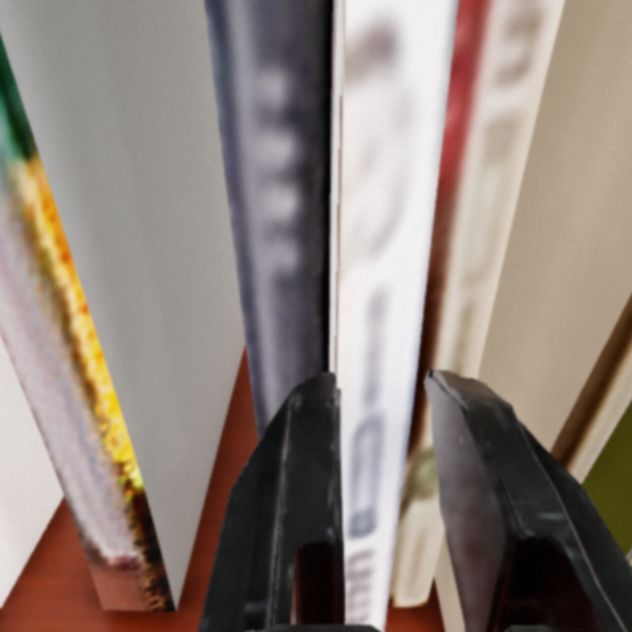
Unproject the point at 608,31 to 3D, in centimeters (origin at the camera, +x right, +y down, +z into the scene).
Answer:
(5.6, -5.5, 9.1)

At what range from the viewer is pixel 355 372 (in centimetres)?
9.1

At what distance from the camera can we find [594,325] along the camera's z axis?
0.098 meters

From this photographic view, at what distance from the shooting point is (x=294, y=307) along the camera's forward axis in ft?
0.347

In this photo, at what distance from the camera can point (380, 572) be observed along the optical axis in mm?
122

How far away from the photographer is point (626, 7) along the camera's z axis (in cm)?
8.7

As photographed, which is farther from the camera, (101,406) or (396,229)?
(101,406)

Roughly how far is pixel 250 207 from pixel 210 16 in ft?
0.104

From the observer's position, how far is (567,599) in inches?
2.14

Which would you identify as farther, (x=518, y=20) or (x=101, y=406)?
(x=101, y=406)

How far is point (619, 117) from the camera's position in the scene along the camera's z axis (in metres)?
0.091

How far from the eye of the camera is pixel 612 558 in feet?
0.198

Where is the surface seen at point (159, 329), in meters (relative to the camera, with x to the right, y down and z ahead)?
(-0.046, 0.004, 0.150)

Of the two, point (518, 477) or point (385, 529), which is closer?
point (518, 477)

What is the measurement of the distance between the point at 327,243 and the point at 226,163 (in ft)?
0.078

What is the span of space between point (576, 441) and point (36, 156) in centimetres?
12.1

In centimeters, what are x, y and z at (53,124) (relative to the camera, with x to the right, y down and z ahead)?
(-4.8, -3.5, 9.2)

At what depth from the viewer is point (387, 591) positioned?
126 mm

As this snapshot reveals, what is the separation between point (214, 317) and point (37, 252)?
0.399 ft

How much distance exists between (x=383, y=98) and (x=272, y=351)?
0.061m

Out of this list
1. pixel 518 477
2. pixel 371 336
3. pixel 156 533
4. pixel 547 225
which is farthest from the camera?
pixel 156 533

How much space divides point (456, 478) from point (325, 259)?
0.152ft

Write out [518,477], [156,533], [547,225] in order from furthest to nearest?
[156,533] → [547,225] → [518,477]
